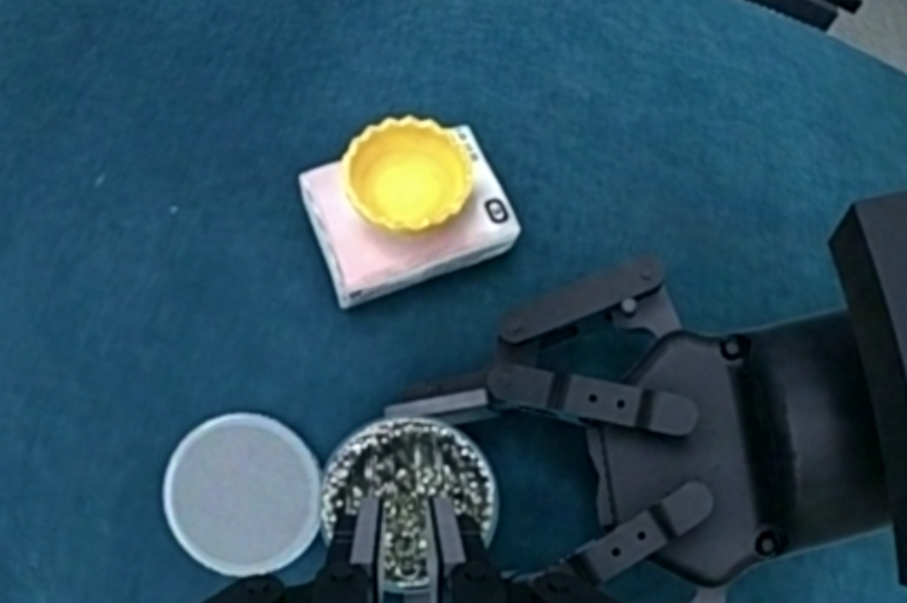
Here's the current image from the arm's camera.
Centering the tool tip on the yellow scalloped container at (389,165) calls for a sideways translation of 6 mm left.
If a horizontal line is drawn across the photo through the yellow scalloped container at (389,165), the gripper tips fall below it.
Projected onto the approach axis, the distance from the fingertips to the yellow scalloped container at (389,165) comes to 92 mm.
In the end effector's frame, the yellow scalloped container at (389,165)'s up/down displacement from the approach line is 106 mm up.
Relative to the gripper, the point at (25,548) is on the left.
